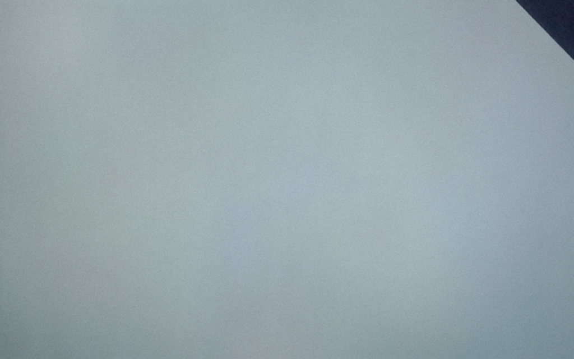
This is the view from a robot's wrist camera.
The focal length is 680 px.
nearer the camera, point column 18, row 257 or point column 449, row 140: point column 18, row 257
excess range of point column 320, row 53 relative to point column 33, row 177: 12 cm
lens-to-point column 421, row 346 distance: 38 cm
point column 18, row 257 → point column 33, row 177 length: 4 cm
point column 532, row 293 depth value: 44 cm
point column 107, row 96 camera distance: 35 cm
